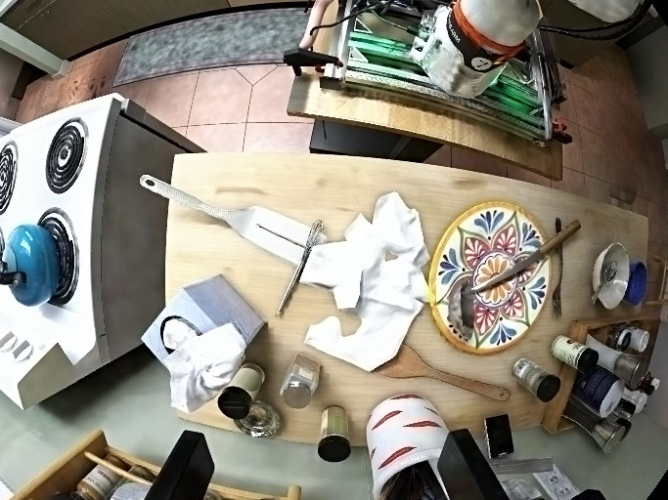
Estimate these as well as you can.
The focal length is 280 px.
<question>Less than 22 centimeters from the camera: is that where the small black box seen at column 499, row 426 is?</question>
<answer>No.</answer>
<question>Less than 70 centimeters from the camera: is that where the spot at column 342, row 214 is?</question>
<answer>Yes.</answer>
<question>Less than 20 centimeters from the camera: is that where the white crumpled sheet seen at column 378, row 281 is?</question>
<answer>No.</answer>
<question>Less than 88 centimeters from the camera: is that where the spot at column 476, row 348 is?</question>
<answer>Yes.</answer>
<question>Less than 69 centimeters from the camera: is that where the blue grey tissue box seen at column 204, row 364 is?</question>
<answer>Yes.</answer>
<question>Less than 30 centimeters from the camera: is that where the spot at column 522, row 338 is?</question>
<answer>No.</answer>
